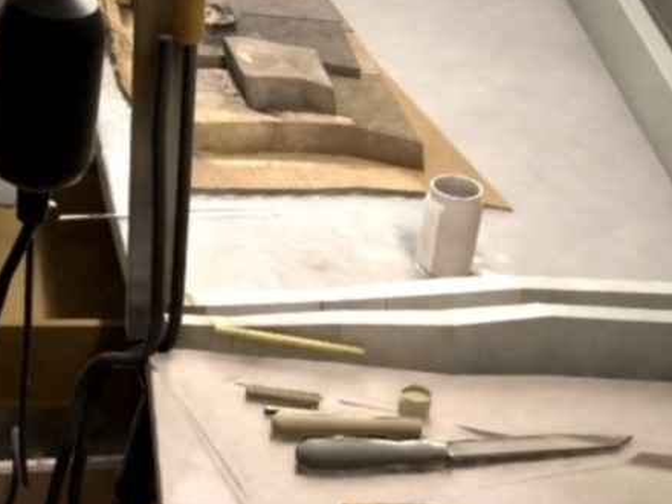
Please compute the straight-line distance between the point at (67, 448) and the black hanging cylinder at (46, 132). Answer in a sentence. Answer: The segment joining the point at (67, 448) and the black hanging cylinder at (46, 132) has a length of 54 cm.
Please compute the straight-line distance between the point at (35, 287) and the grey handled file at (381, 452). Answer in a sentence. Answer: The segment joining the point at (35, 287) and the grey handled file at (381, 452) has a length of 63 cm.
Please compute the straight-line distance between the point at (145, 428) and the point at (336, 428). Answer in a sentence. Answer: The segment joining the point at (145, 428) and the point at (336, 428) has a length of 23 cm.
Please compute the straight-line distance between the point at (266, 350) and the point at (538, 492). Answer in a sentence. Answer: The segment joining the point at (266, 350) and the point at (538, 492) has a length of 30 cm.
